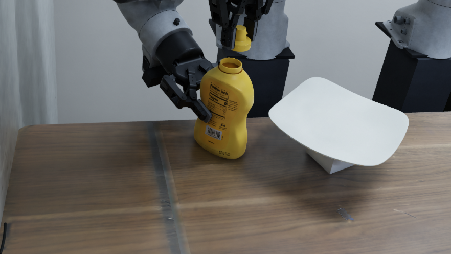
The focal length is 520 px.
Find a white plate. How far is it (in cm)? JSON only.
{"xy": [357, 117], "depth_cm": 94.2}
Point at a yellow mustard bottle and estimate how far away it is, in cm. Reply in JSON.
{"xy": [231, 107], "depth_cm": 84.9}
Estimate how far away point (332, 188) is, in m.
0.872
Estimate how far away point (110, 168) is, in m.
0.838
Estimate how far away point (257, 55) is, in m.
1.224
